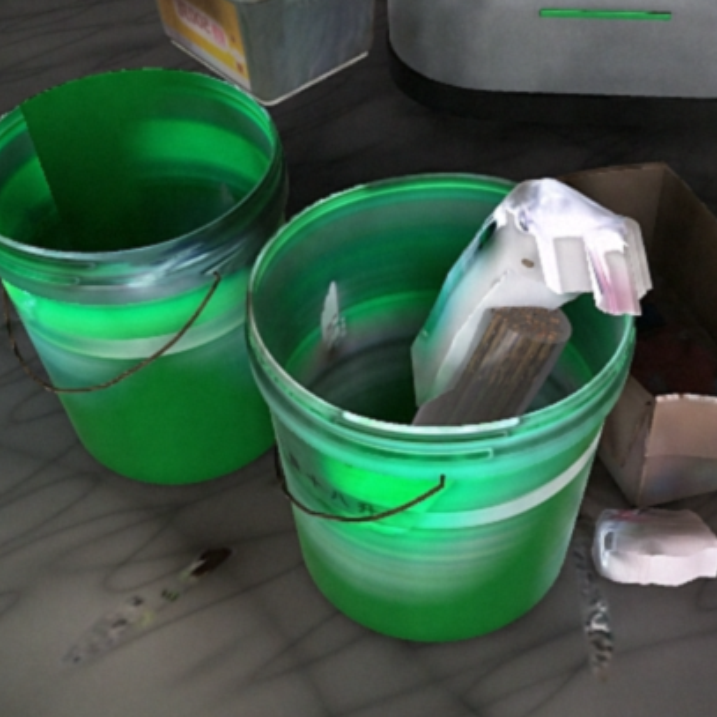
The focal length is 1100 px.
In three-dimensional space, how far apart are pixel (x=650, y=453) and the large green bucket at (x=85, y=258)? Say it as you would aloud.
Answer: five hundred forty-three millimetres
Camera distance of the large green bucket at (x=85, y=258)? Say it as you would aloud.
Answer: nine hundred six millimetres
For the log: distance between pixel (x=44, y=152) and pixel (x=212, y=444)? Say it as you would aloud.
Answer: three hundred thirty-nine millimetres
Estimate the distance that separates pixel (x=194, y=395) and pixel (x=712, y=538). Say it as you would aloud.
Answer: four hundred ninety-four millimetres
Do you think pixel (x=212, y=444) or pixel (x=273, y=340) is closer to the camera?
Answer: pixel (x=273, y=340)
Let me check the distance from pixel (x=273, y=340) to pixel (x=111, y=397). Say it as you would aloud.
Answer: one hundred ninety-eight millimetres
